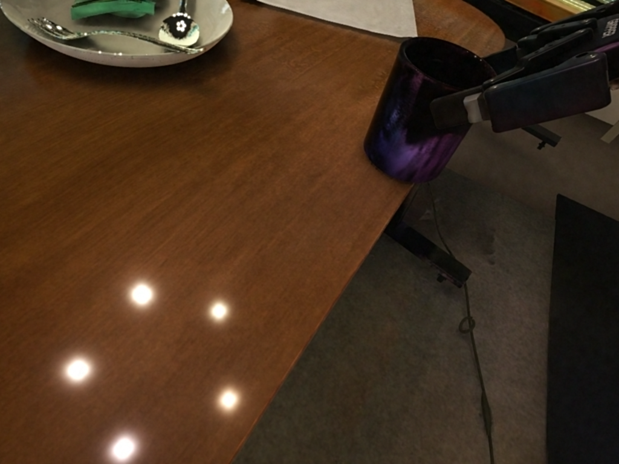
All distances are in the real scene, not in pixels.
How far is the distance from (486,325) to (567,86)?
116.8 centimetres

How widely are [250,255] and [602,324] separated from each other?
5.002ft

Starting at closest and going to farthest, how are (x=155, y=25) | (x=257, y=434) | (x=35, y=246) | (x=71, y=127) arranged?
(x=35, y=246) < (x=71, y=127) < (x=155, y=25) < (x=257, y=434)

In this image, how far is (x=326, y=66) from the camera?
1.456 ft

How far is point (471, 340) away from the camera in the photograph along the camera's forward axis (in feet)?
3.82

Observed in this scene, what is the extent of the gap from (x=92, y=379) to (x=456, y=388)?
1089 mm

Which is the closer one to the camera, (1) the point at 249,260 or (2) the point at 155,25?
(1) the point at 249,260

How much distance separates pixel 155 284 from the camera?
9.15 inches

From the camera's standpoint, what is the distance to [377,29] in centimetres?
53.2

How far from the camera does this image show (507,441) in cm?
99.9

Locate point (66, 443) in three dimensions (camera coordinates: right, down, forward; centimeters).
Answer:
(-11.6, 10.1, 17.5)

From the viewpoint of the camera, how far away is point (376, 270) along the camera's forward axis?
4.132 feet

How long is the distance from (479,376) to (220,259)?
106.9 centimetres

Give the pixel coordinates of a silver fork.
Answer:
(177, 49)

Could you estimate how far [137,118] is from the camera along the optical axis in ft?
1.06

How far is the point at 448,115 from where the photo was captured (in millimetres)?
269

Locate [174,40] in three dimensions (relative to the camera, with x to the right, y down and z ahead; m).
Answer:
(-0.147, -0.208, 0.398)

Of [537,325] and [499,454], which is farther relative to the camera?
[537,325]
